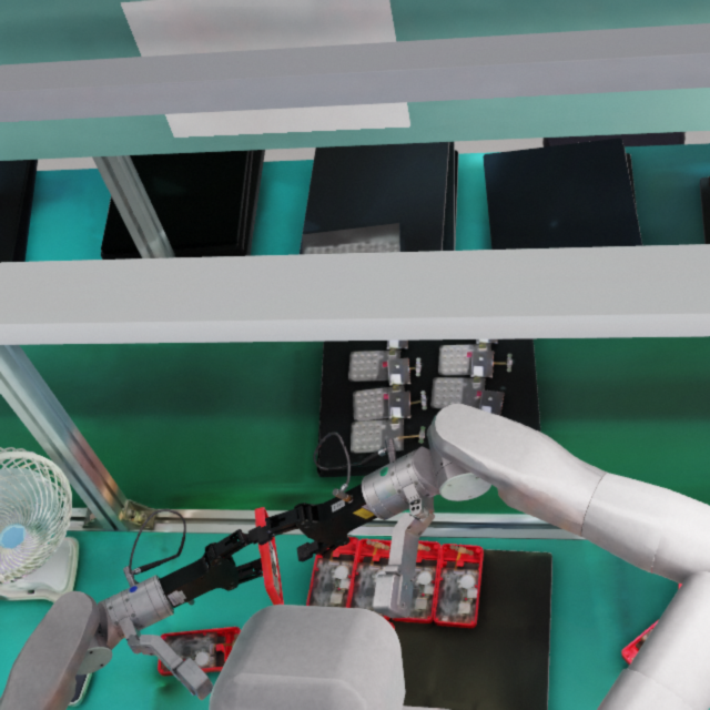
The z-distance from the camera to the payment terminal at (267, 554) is 1.5 m.
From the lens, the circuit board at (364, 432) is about 1.9 m away.
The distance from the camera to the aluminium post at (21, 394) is 1.6 m.
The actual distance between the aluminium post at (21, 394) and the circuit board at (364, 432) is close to 0.6 m.
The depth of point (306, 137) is 1.5 m.
